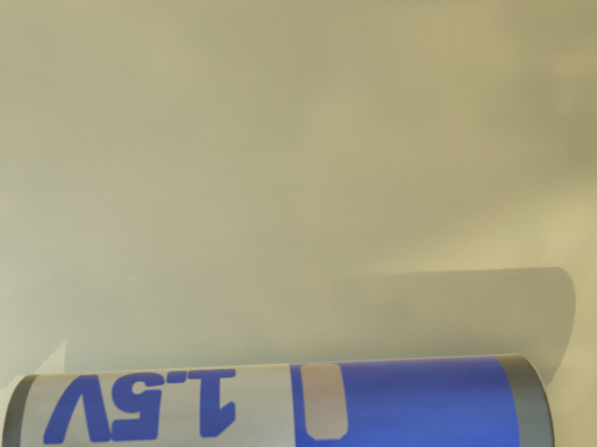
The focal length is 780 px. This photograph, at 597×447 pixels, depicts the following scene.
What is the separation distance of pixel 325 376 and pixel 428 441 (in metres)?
0.011

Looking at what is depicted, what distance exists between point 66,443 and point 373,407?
2.7 centimetres

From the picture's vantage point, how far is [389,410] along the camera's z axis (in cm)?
6.8

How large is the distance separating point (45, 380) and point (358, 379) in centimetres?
2.9

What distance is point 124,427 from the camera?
0.066m

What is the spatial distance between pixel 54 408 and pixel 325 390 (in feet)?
0.079

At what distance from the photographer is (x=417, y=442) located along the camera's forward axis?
67 mm

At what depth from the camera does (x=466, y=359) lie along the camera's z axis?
0.073 meters

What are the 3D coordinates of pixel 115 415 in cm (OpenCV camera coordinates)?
(-1.6, 1.7, 6.7)

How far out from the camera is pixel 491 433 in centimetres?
6.7

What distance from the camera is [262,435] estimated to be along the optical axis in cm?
6.7

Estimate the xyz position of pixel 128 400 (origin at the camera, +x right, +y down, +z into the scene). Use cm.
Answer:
(-1.5, 1.6, 6.8)

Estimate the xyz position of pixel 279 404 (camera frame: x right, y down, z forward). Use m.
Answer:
(-0.002, 0.016, 0.068)

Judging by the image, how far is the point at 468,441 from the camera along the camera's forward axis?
0.067 metres

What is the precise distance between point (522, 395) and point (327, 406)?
0.057 ft

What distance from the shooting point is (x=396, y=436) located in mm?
67

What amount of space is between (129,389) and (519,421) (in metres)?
0.035

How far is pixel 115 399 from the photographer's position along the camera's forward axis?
68 mm
